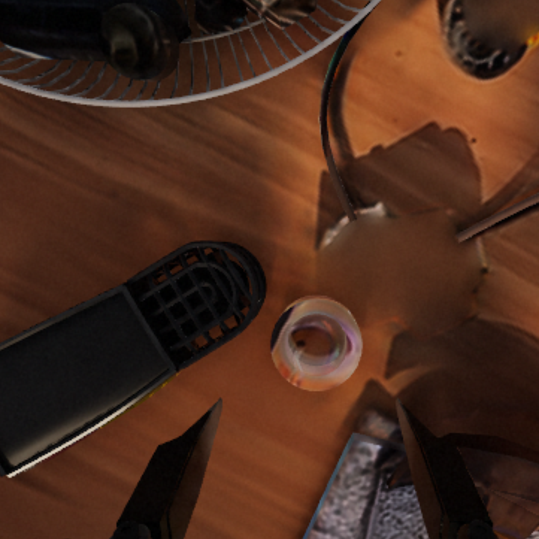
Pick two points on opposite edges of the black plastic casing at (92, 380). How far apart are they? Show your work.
Actual span ≈ 6.0 cm
Edges: (58, 313), (113, 420)
Span in pixels = √((113 − 58)² + (420 − 313)²) = 120 px
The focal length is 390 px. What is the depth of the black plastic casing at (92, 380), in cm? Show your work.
Depth = focal length × actual span / span in pixels = 390 × 6.0 / 120 = 19.5 cm
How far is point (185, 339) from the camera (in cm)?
19.3
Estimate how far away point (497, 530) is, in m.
0.20
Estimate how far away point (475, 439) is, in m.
0.21
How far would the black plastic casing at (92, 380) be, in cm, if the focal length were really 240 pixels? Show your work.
Depth = focal length × actual span / span in pixels = 240 × 6.0 / 120 = 12.0 cm
